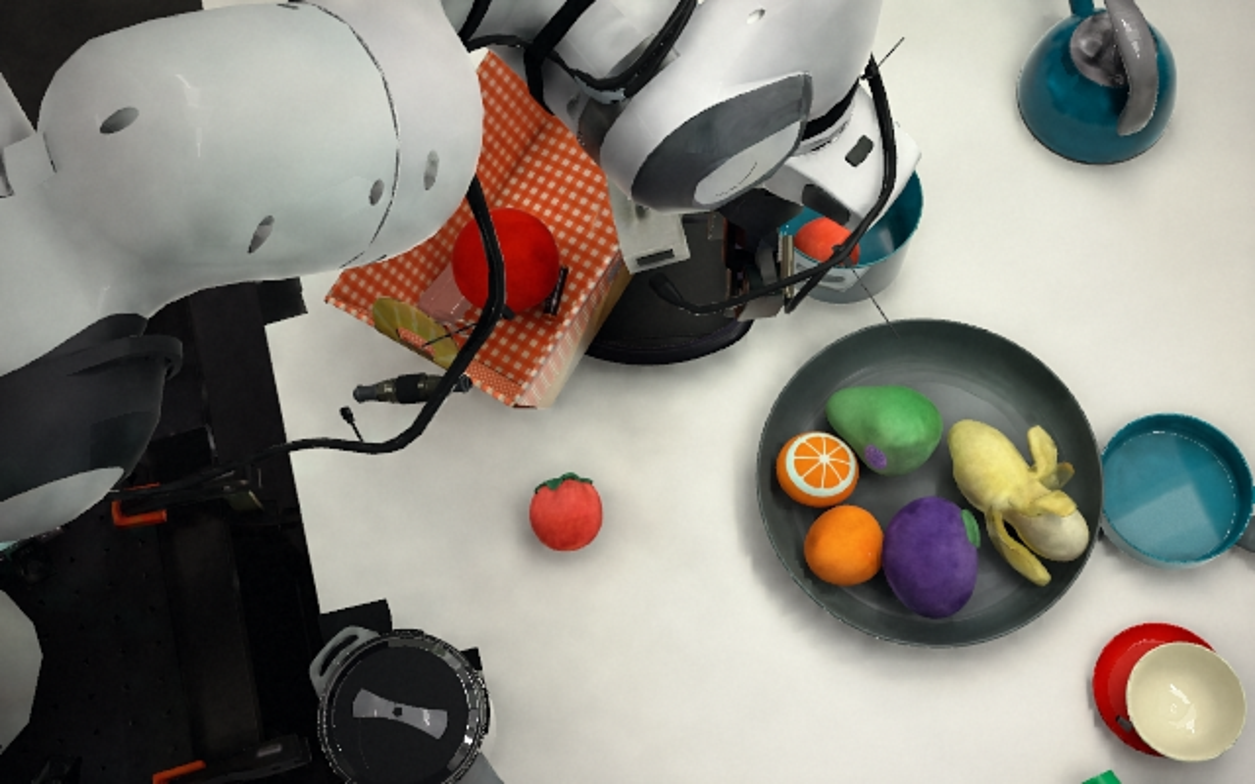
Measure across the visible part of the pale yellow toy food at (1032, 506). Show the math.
Real size ≈ 11.2 cm
Edge pixels: (983, 423), (1065, 560)
Apparent size = √((1065 − 983)² + (560 − 423)²) = 160 px
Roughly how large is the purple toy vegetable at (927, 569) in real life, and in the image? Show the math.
Real size ≈ 8.5 cm
Edge pixels: (924, 616), (934, 496)
Apparent size = √((934 − 924)² + (616 − 496)²) = 120 px
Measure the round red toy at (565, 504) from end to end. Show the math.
Real size ≈ 5.5 cm
Edge pixels: (565, 474), (565, 550)
Apparent size = 550 − 474 = 76 px
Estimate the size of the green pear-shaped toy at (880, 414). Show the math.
Real size ≈ 7.4 cm
Edge pixels: (854, 388), (926, 460)
Apparent size = √((926 − 854)² + (460 − 388)²) = 102 px
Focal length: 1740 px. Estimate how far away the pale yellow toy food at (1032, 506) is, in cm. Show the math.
Distance = focal length × real size ÷ apparent size = 1740 × 11.2 ÷ 160 = 121.8 cm
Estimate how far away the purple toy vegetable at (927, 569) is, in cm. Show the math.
Distance = focal length × real size ÷ apparent size = 1740 × 8.5 ÷ 120 = 123.2 cm
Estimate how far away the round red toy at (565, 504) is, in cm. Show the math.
Distance = focal length × real size ÷ apparent size = 1740 × 5.5 ÷ 76 = 125.9 cm
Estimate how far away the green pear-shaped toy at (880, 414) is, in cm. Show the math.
Distance = focal length × real size ÷ apparent size = 1740 × 7.4 ÷ 102 = 126.2 cm
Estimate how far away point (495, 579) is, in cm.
128.4
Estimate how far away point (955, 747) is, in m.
1.23
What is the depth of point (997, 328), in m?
1.33
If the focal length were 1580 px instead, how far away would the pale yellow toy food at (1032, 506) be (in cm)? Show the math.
Distance = focal length × real size ÷ apparent size = 1580 × 11.2 ÷ 160 = 110.6 cm
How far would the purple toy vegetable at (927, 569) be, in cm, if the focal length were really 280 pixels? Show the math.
Distance = focal length × real size ÷ apparent size = 280 × 8.5 ÷ 120 = 19.8 cm
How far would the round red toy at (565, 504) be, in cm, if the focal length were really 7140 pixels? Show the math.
Distance = focal length × real size ÷ apparent size = 7140 × 5.5 ÷ 76 = 516.7 cm
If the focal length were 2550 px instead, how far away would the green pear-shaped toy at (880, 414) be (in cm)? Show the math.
Distance = focal length × real size ÷ apparent size = 2550 × 7.4 ÷ 102 = 185.0 cm
